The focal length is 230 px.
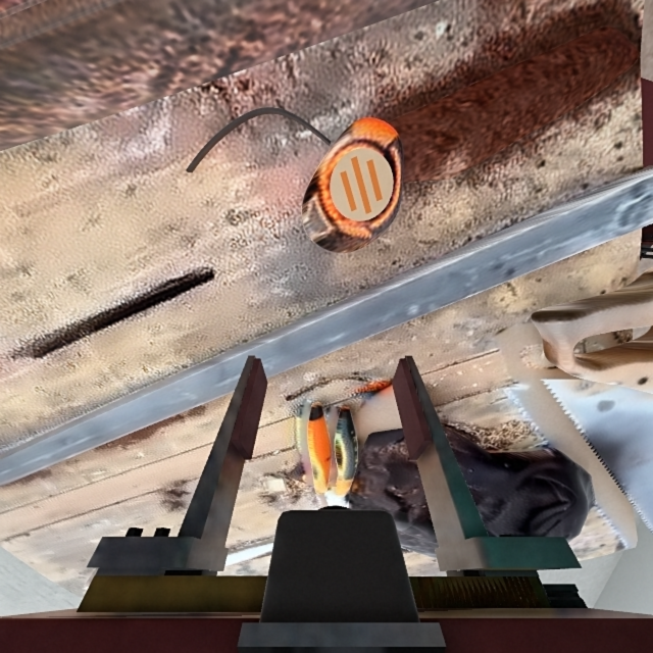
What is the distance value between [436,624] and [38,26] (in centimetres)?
24.8

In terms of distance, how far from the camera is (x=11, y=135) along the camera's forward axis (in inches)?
6.66

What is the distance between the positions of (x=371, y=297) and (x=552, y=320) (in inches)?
5.92

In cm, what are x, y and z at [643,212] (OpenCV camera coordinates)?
(23.0, -8.3, 16.9)

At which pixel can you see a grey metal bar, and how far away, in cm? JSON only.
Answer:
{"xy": [633, 212], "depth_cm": 16.9}

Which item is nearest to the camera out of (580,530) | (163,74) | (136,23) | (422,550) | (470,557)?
(470,557)

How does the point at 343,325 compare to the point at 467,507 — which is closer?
the point at 467,507

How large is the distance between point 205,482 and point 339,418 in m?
0.194

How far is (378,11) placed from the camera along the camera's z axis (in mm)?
145

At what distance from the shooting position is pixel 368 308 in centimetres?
20.0

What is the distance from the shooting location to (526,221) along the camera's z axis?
0.618 feet

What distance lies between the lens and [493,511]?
0.866ft

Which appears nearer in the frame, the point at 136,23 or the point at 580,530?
the point at 136,23

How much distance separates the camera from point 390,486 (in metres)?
0.281

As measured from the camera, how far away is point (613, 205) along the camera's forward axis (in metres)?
0.168

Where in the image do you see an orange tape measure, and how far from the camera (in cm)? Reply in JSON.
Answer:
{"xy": [373, 176], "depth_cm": 15.2}

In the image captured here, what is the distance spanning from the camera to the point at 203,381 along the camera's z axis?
231mm

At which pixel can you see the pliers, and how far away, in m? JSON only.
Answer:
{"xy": [347, 471], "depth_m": 0.280}

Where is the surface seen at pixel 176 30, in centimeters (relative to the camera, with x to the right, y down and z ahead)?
(-8.0, -15.8, 12.4)

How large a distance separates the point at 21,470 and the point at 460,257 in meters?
0.545
